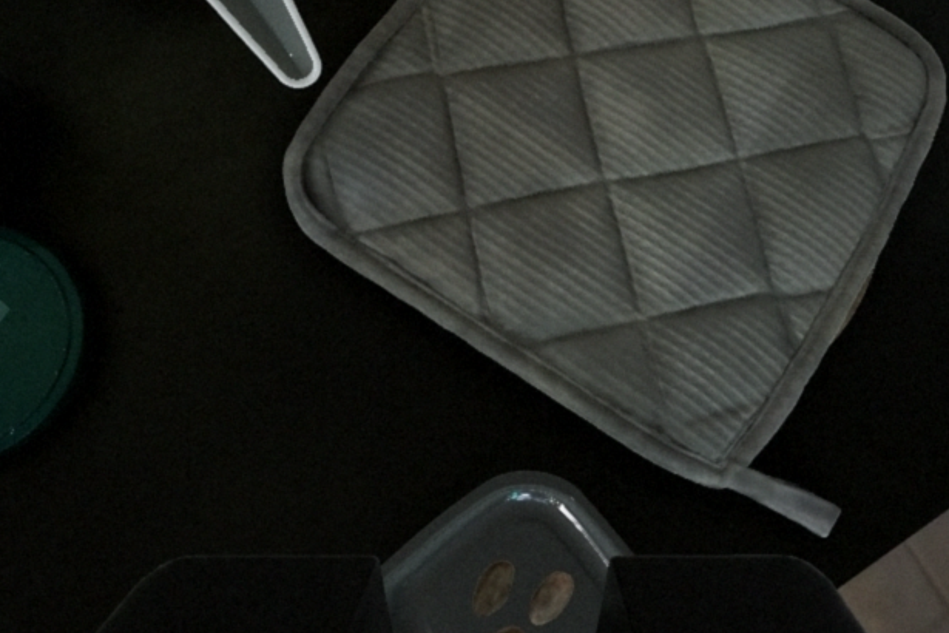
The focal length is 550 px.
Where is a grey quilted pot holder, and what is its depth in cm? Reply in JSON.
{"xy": [701, 152], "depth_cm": 21.1}
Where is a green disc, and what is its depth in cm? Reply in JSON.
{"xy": [13, 352], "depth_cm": 19.3}
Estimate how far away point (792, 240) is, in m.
0.207
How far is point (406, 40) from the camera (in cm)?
21.2
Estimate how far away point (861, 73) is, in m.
0.220
